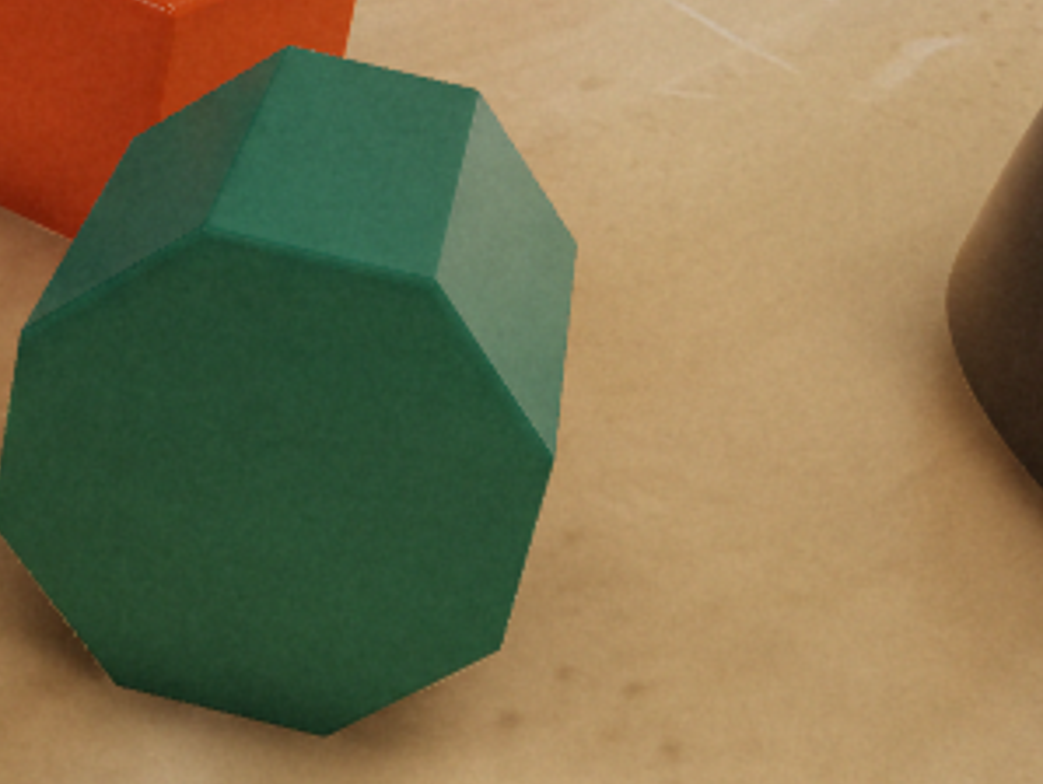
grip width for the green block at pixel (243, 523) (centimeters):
3.6
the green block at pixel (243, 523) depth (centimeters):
16.4
